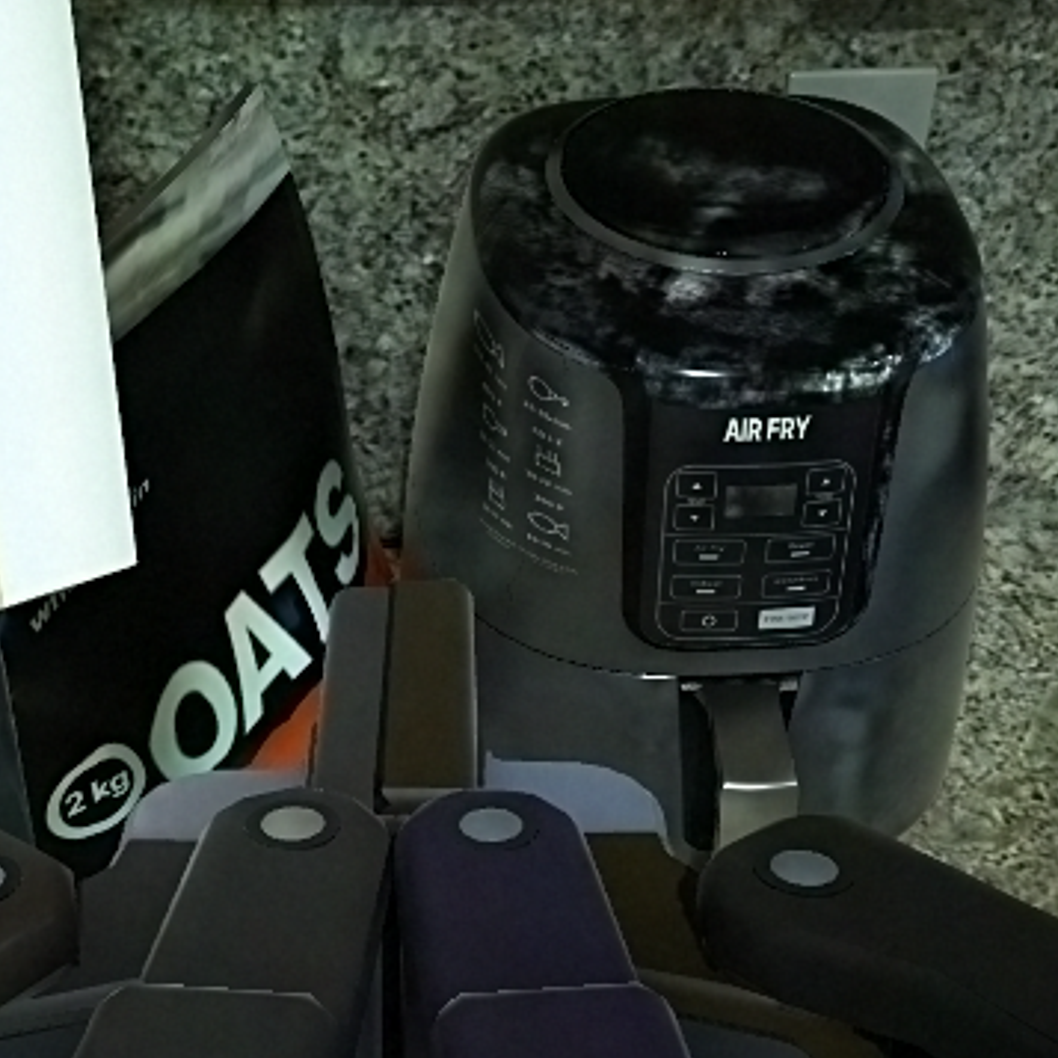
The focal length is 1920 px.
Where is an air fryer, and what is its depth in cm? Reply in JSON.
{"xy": [751, 481], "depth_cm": 74.2}
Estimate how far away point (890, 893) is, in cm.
11.0
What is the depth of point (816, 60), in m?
0.941
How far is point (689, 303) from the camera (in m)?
0.746
